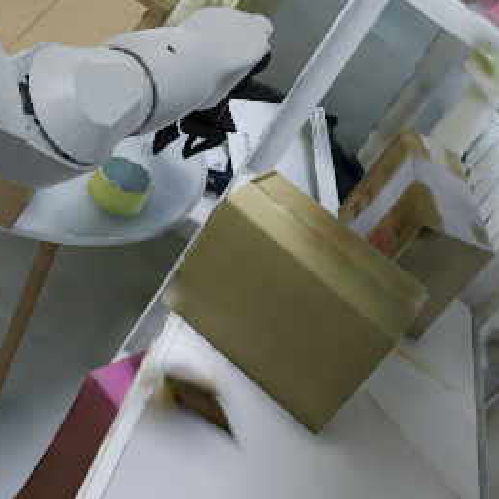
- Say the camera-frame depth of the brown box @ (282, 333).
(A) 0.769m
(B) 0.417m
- (A) 0.769m
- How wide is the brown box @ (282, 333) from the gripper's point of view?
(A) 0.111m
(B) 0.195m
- (B) 0.195m
